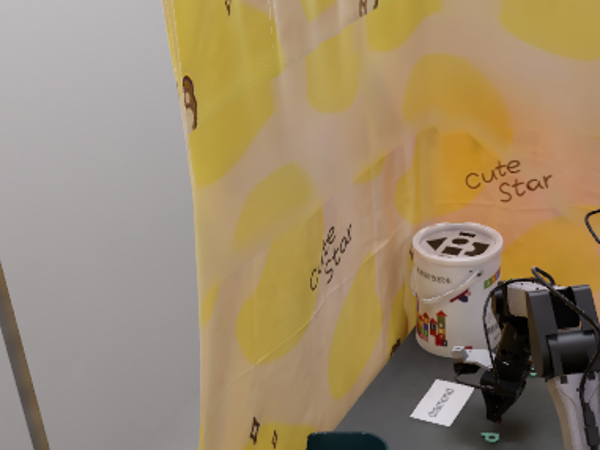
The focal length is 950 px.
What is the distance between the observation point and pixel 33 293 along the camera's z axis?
8.173 ft

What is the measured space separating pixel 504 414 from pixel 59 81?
142.9cm

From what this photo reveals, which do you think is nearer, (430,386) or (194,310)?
(430,386)

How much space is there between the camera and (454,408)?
5.755 ft

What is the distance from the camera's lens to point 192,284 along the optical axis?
3.099 m

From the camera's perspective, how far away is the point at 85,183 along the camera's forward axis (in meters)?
2.606

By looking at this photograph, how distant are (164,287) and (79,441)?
532 mm

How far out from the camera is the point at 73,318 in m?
2.631

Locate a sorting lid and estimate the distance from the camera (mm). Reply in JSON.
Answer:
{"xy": [425, 255], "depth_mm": 1843}

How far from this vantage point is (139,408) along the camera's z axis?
2.940 meters

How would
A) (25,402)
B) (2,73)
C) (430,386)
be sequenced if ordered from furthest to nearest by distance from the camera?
(2,73) > (430,386) > (25,402)

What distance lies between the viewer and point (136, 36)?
2705 mm

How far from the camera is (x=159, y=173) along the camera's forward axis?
2876 millimetres

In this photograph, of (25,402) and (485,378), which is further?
(485,378)

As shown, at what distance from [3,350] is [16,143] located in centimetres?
51.6

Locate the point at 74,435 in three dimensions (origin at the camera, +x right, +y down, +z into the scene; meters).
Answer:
(-0.632, 0.592, 2.698)

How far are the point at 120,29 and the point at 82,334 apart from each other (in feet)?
2.769

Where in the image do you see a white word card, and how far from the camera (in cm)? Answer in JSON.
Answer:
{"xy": [433, 408], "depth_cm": 176.0}

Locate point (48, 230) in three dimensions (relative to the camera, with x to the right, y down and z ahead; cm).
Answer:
(-64.9, 1.6, 250.6)
